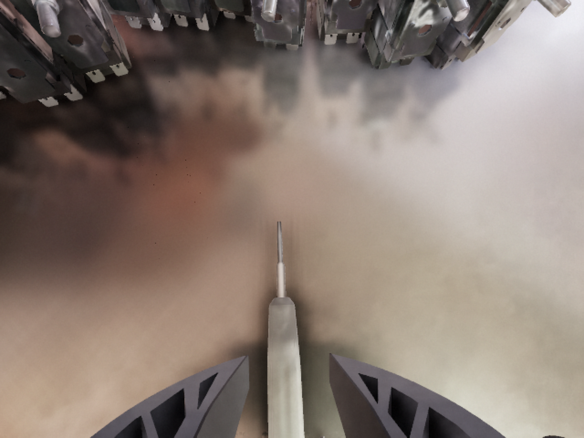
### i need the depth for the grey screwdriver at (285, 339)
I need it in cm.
12.4 cm

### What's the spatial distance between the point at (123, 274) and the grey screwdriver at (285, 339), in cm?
7.7 cm

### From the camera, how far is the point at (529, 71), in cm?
17.6 cm

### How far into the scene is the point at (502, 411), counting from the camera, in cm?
13.0 cm

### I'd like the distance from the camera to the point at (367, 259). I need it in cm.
14.6 cm

